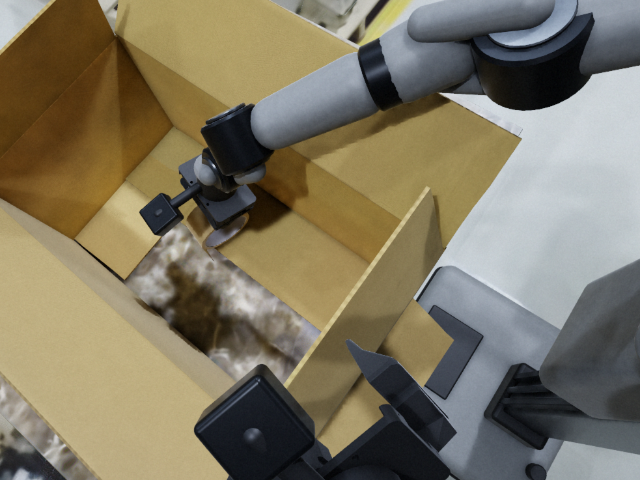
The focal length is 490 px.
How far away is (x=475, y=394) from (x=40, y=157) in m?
1.14

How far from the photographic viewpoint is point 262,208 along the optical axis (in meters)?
0.85

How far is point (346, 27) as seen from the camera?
175.6 centimetres

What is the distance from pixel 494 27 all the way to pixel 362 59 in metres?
0.11

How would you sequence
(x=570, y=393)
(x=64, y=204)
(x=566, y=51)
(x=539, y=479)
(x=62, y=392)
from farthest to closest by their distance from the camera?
(x=539, y=479) → (x=64, y=204) → (x=570, y=393) → (x=62, y=392) → (x=566, y=51)

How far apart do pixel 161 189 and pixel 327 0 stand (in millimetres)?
1140

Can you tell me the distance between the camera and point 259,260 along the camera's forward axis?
819 mm

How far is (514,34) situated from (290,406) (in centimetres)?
31.4

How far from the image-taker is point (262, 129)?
47.3 centimetres

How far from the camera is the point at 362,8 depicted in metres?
1.78

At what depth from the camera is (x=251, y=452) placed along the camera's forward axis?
21.9cm

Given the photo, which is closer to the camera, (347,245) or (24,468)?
(347,245)

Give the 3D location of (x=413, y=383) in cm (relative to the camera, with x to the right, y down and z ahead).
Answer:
(5.4, 8.4, 29.1)

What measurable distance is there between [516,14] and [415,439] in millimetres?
297

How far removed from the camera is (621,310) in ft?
1.74

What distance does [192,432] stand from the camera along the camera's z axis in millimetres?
469

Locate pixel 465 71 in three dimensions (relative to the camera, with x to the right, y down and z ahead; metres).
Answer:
(0.123, -0.144, 0.422)

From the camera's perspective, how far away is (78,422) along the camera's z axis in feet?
1.38

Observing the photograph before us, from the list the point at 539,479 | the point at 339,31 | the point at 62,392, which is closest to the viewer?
the point at 62,392

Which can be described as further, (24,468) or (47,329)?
(24,468)

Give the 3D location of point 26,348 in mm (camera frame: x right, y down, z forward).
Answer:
(-284, 105, 453)

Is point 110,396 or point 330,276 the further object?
point 330,276

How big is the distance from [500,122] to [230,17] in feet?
1.75
